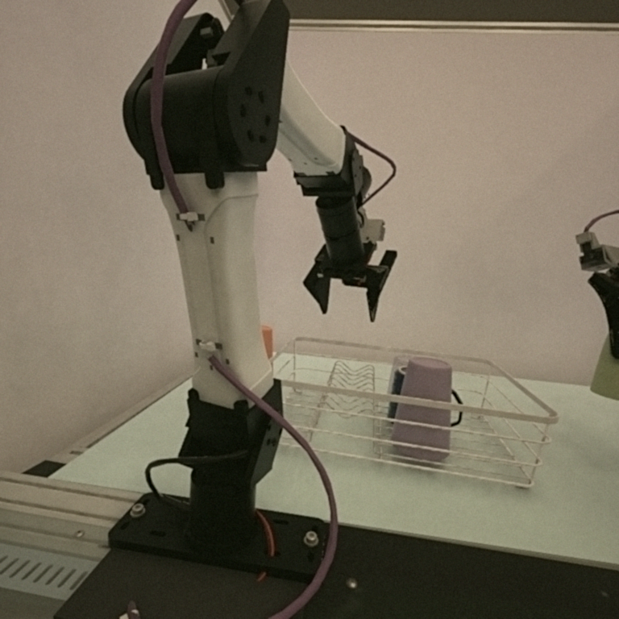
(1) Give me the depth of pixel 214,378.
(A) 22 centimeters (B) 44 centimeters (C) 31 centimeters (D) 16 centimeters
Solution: (C)
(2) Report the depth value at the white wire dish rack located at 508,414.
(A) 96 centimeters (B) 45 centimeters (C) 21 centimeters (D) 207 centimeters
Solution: (B)
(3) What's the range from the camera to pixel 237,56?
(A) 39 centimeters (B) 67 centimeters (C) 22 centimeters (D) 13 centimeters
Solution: (C)
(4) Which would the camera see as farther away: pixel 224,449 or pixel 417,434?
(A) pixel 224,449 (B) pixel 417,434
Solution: (B)
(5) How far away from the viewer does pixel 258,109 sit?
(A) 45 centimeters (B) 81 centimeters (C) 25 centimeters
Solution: (C)
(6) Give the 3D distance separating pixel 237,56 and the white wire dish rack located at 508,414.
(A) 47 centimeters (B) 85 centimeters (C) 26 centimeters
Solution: (A)
